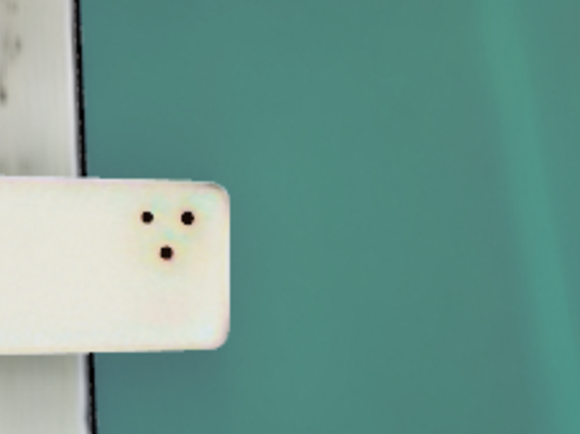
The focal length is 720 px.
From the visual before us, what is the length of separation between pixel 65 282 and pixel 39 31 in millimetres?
101

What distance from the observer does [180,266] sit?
0.673 ft

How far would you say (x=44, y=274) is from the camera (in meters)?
0.189

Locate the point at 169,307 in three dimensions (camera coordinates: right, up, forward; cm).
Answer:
(-3.5, -2.6, 20.3)

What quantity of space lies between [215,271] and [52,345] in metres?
0.052

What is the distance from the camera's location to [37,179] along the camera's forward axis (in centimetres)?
19.0

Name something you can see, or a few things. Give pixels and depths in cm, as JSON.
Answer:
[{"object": "cream phone back cover", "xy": [121, 261], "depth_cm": 19.8}]

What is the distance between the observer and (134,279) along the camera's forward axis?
0.654 feet

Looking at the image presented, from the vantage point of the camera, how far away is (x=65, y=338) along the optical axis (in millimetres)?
191

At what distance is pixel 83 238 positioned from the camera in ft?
0.637

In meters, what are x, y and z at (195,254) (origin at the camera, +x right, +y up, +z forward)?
(-0.028, -0.011, 0.207)

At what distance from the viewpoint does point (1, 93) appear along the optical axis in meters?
0.230

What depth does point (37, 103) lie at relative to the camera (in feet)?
0.772
